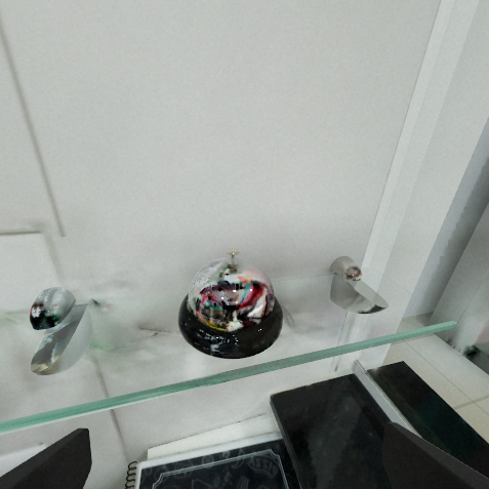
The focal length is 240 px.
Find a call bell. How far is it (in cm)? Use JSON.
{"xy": [229, 293], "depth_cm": 16.8}
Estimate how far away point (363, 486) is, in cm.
26.9
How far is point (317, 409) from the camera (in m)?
0.343
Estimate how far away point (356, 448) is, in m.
0.301
